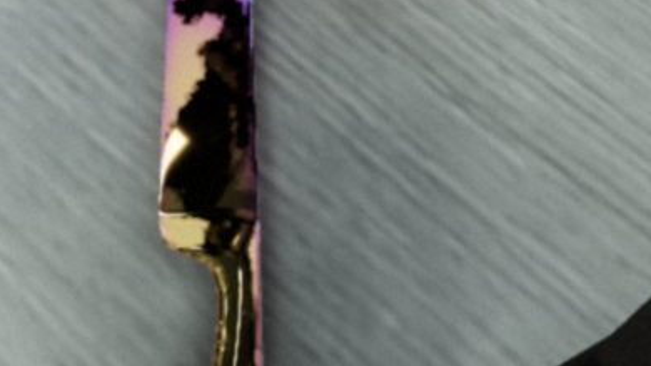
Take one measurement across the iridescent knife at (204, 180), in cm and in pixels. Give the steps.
Real size ≈ 1.9 cm
Endpoints: (160, 182), (256, 178)
Size in the image = √((256 − 160)² + (182 − 178)²) = 96 px
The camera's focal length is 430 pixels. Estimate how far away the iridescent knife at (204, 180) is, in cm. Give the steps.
Distance = focal length × real size / size in the image = 430 × 1.9 / 96 = 8.5 cm
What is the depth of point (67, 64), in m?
0.091
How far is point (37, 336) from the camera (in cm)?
7.9
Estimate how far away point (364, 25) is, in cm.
9.5
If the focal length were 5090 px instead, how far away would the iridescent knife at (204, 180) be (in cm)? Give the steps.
Distance = focal length × real size / size in the image = 5090 × 1.9 / 96 = 100.7 cm
